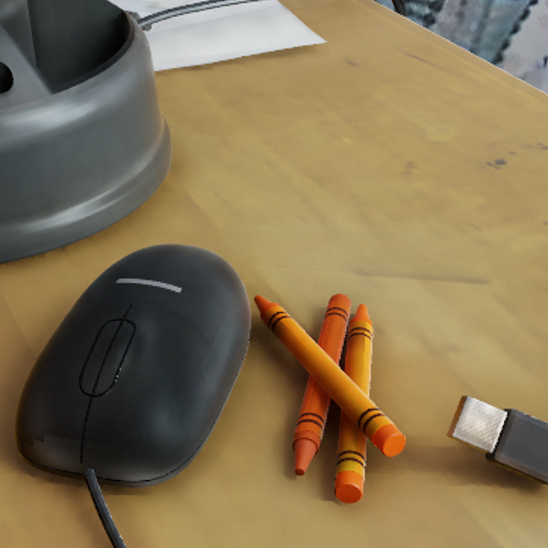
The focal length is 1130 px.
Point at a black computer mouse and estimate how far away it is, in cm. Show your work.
Pixel: (143, 407)
Endpoints: (58, 327), (222, 408)
Apparent size = sqrt((222 - 58)^2 + (408 - 327)^2) = 183 px
Real size: about 5.5 cm
Distance = focal length * real size / apparent size = 1130 * 5.5 / 183 = 34.0 cm
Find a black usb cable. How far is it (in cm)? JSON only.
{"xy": [535, 445], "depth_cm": 30.3}
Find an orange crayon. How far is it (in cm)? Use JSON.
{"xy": [368, 421], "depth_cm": 31.5}
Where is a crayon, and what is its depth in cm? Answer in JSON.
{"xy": [351, 491], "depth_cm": 30.5}
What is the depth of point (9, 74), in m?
0.415
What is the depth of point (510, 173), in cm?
46.0
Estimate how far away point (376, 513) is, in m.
0.304
